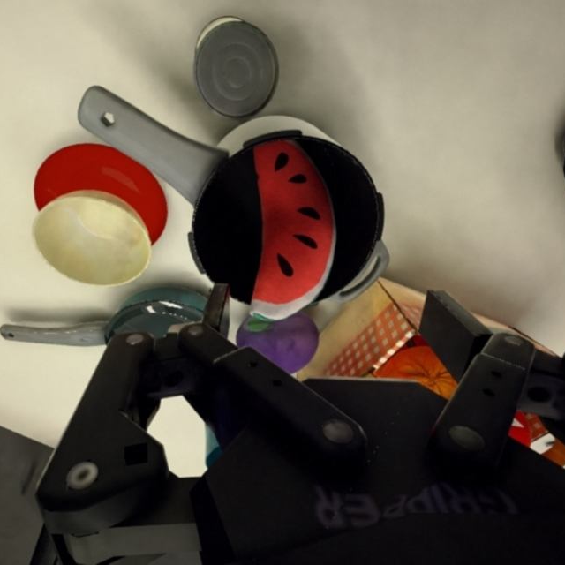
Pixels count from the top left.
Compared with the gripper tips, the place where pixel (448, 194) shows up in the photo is higher.
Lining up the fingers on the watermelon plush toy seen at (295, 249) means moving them 0.8 centimetres left and 0.5 centimetres up.
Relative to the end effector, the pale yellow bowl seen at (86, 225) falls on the left.
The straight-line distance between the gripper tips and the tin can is 11.8 centimetres.
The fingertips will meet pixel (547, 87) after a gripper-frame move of 17.5 centimetres right, 9.8 centimetres up and 14.8 centimetres forward.
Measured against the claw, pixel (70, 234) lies left.
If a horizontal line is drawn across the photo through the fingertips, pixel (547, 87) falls above it.
